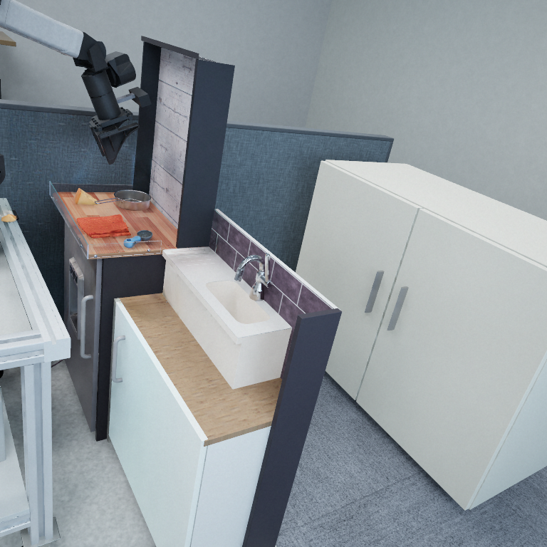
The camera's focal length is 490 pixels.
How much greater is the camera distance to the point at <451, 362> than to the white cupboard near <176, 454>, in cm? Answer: 37.1
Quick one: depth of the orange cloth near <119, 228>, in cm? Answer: 118.6
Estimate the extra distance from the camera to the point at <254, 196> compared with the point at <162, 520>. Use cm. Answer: 78.3
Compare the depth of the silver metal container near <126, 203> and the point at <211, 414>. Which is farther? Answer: silver metal container near <126, 203>
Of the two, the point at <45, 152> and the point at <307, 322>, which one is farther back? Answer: point at <45, 152>
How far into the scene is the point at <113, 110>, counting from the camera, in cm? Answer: 116.8
